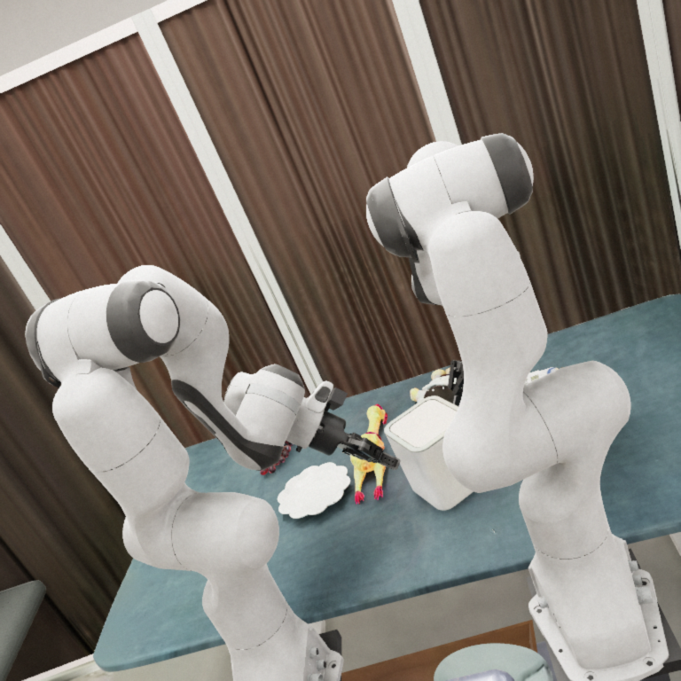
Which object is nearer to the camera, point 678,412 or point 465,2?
point 678,412

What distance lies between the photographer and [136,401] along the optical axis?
0.896m

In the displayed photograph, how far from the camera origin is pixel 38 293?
1840mm

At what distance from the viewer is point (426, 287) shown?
51.09 inches

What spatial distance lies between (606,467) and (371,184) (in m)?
0.865

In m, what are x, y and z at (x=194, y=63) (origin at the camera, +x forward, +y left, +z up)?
(1.639, 0.336, 0.638)

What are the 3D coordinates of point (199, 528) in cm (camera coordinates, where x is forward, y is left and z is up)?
(96.2, 19.0, -25.5)

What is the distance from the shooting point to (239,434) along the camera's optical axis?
114.7 centimetres

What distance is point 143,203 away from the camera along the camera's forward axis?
1771 mm

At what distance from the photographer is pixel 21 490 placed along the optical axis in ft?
6.805

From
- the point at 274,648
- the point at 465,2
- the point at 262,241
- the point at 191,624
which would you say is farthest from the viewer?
the point at 262,241

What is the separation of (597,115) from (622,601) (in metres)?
1.138

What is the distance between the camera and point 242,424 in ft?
3.796

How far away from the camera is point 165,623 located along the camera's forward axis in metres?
1.414

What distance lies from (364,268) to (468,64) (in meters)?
0.553

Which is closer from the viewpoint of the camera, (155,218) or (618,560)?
(618,560)

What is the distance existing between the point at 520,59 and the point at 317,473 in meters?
1.041

